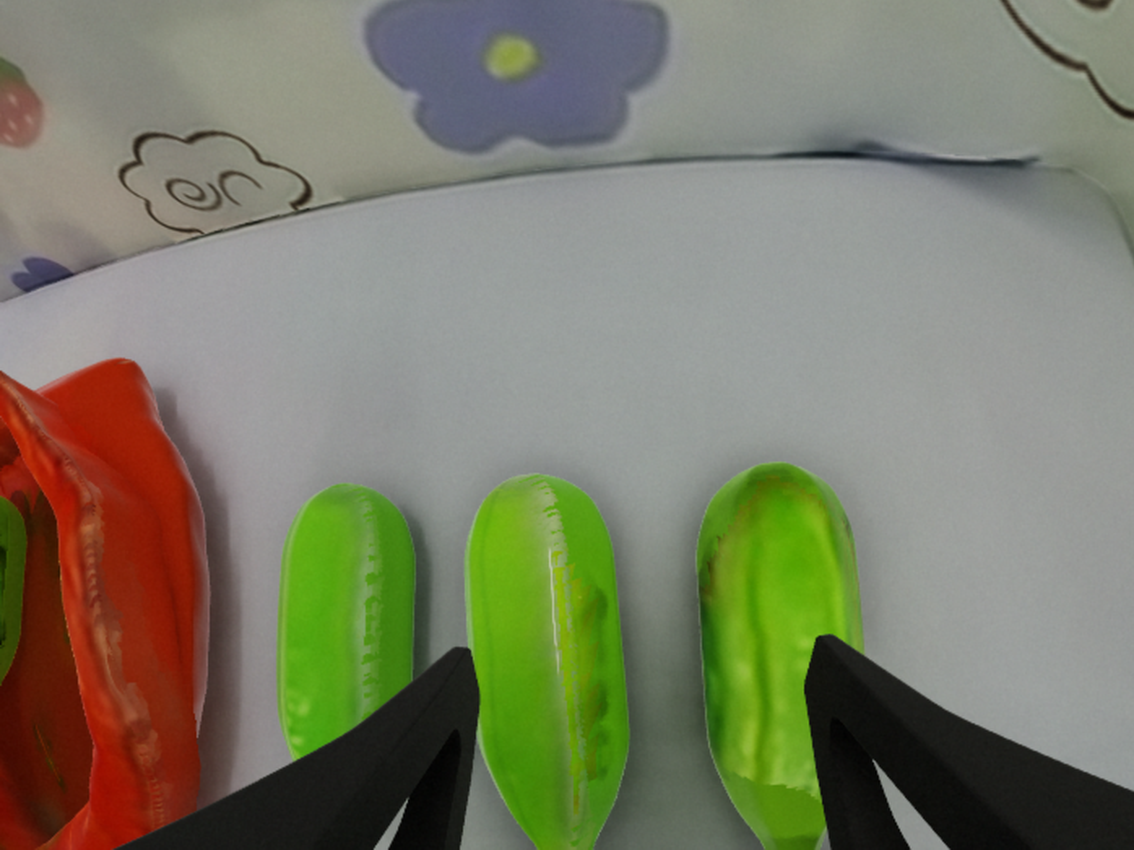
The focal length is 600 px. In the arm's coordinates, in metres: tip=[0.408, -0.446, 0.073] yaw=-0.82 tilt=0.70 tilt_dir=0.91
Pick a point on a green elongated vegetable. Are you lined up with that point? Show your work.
Green elongated vegetable: at (577, 740)
Going straight down, the gripper lands at: (670, 639)
Error right in the image ≈ -0.022 m
Error up in the image ≈ -0.026 m
Image right, in the arm's axes = (cos(yaw), sin(yaw)) = (cos(-0.82), sin(-0.82)) = (0.682, -0.731)
Image up, in the arm's axes = (-sin(yaw), cos(yaw)) = (0.731, 0.682)
Move = error right × image right + error up × image up = -0.022 × (0.682, -0.731) + (-0.026) × (0.731, 0.682) = (-0.034, -0.002) m
Goal = tip + move = (0.408, -0.446) + (-0.034, -0.002) = (0.374, -0.448) m
Length of the move = √((-0.034)² + (-0.002)²) = 0.034 m
Lined up (within 0.02 m)? 0.034 ≥ 0.02, so no
